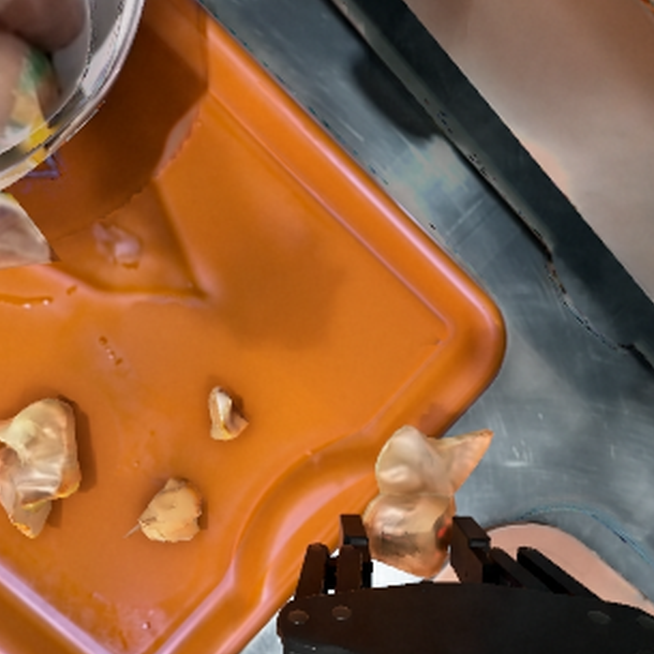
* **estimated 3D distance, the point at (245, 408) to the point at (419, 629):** 20.5cm
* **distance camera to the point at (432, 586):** 13.4cm
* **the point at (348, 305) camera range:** 31.8cm
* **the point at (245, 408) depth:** 30.7cm
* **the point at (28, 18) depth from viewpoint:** 21.3cm
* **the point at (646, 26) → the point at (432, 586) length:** 16.2cm
